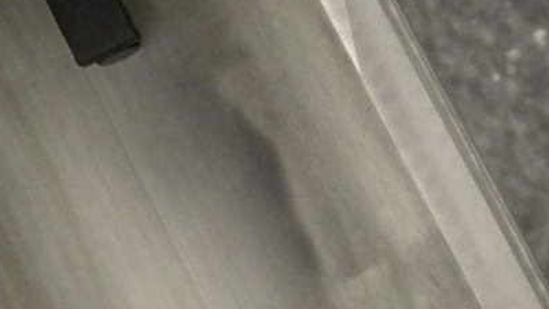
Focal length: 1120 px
Between the surface at column 218, row 154 and the surface at column 496, row 195, the one lying at greater depth is the surface at column 218, row 154.
Seen from the camera, the surface at column 342, row 46 lies at a depth of 115 centimeters.
Looking through the camera, the surface at column 165, row 249 is about 116 centimeters away.
The z-distance from the camera to the surface at column 250, row 232 is 115 centimeters.
In camera coordinates, the surface at column 327, row 78 has a depth of 115 centimeters.
